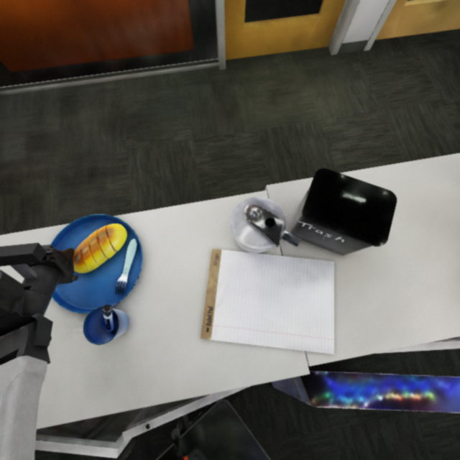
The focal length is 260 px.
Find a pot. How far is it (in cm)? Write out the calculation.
Pixel: (257, 231)
Edge pixels: (243, 200), (272, 246)
Size in pixels = √((272 − 243)² + (246 − 200)²) = 54 px
True size ≈ 12.6 cm
Distance from the camera = focal length × true size ÷ size in pixels = 260 × 12.6 ÷ 54 = 60.7 cm
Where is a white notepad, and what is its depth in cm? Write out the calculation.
Pixel: (269, 313)
Edge pixels: (205, 293), (334, 307)
Size in pixels = √((334 − 205)² + (307 − 293)²) = 130 px
True size ≈ 31.1 cm
Distance from the camera = focal length × true size ÷ size in pixels = 260 × 31.1 ÷ 130 = 62.2 cm
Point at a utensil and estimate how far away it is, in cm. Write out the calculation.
Pixel: (125, 273)
Edge pixels: (118, 294), (134, 238)
Size in pixels = √((134 − 118)² + (294 − 238)²) = 58 px
True size ≈ 14.1 cm
Distance from the camera = focal length × true size ÷ size in pixels = 260 × 14.1 ÷ 58 = 63.2 cm
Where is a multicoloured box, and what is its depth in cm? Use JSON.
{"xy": [323, 389], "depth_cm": 61.3}
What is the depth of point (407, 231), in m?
0.680
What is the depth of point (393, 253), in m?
0.665
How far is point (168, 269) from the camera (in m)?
0.656
